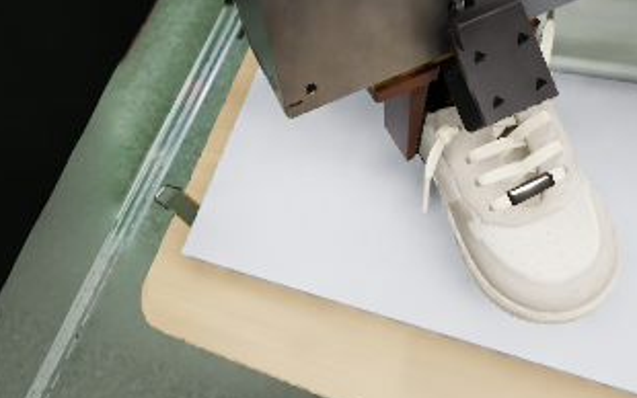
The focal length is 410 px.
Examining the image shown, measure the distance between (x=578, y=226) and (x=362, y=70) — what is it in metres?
0.123

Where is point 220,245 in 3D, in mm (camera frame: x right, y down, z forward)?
(-79, 43, 332)

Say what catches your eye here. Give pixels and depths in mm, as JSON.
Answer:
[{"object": "cream sneaker", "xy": [512, 208], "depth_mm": 192}]

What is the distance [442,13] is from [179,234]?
0.295 meters

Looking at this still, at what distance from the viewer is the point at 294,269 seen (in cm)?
30.7

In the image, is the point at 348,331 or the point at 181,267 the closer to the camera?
the point at 348,331

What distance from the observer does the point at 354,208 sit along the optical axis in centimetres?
31.7

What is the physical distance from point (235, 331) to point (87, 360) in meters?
0.866

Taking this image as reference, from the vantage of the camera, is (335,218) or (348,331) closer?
(348,331)

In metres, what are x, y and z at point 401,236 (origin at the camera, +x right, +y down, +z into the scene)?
(0.060, 0.033, 0.298)

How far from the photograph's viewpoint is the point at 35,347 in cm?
100.8

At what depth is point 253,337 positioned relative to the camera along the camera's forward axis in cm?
31.1

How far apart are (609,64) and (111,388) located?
3.495 ft

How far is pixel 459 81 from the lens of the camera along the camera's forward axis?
15.6 centimetres

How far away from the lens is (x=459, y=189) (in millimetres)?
201

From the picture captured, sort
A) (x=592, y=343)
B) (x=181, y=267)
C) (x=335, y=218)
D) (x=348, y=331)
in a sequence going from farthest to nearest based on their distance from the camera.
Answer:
(x=181, y=267) → (x=335, y=218) → (x=348, y=331) → (x=592, y=343)

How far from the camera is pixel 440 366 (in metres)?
0.269

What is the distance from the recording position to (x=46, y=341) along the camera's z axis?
1.009m
